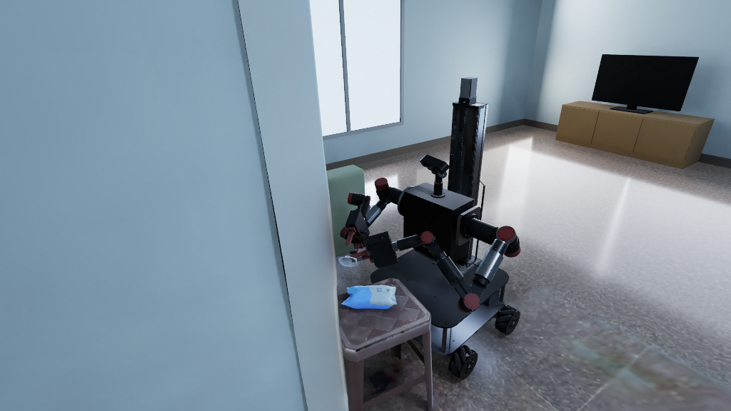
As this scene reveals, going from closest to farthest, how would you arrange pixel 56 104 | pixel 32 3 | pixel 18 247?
pixel 32 3
pixel 56 104
pixel 18 247

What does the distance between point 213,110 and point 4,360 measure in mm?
529

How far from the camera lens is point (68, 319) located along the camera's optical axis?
2.002ft

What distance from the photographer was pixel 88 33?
0.494 meters

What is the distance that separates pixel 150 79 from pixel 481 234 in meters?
1.310

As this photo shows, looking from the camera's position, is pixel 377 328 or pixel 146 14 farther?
pixel 377 328

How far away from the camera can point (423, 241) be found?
1.355 m

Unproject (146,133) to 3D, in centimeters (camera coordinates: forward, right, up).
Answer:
(57.2, -35.1, 11.6)

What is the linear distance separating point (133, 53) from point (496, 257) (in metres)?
1.265

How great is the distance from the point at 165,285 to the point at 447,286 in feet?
4.759

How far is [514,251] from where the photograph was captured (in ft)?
4.808

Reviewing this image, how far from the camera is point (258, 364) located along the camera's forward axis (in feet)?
2.837

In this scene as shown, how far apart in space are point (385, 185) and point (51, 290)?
1496 millimetres

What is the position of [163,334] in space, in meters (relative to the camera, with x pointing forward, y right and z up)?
(0.709, -0.402, -0.256)

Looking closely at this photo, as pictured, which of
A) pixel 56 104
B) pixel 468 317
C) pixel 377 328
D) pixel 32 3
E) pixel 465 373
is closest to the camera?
pixel 32 3

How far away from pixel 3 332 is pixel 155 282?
21.6cm

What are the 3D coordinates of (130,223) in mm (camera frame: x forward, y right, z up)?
(608, -399, -31)

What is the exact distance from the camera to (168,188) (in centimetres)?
61.9

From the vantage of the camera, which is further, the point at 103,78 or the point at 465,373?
the point at 465,373

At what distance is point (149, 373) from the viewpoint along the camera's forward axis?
2.376 feet

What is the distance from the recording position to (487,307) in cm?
194.6

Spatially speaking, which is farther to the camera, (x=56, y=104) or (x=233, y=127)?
(x=233, y=127)

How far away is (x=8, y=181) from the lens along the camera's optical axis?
1.659 ft
